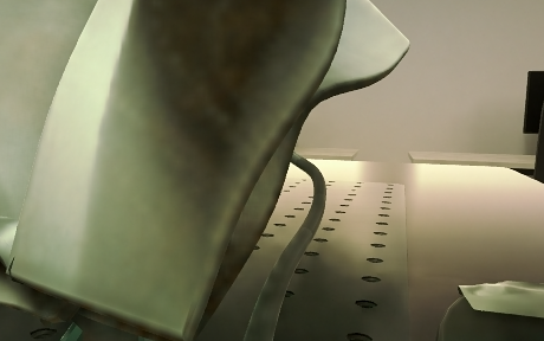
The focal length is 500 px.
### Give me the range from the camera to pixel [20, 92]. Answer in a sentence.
It's 0.092 meters away.

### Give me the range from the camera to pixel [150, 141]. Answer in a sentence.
It's 0.068 meters away.

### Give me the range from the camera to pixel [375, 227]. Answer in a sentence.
It's 0.264 meters away.

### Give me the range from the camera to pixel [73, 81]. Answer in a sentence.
It's 0.075 meters away.

